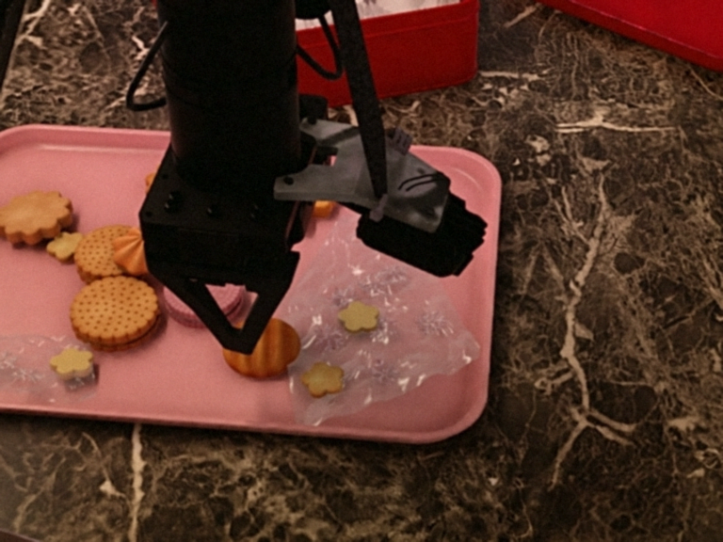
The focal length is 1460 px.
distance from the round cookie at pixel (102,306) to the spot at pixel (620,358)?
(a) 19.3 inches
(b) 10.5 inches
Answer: (b) 10.5 inches
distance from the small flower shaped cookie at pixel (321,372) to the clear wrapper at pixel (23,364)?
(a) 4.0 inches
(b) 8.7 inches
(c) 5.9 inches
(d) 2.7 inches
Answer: (c) 5.9 inches
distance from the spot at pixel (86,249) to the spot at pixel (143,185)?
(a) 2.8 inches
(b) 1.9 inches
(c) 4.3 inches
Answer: (a) 2.8 inches
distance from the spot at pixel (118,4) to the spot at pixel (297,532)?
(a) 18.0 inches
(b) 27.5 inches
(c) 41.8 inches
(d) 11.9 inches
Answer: (a) 18.0 inches
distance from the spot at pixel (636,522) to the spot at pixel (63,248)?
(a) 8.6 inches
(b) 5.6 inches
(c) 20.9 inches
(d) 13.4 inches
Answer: (d) 13.4 inches
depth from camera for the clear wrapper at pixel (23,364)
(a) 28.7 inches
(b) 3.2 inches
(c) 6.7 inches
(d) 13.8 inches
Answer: (a) 28.7 inches
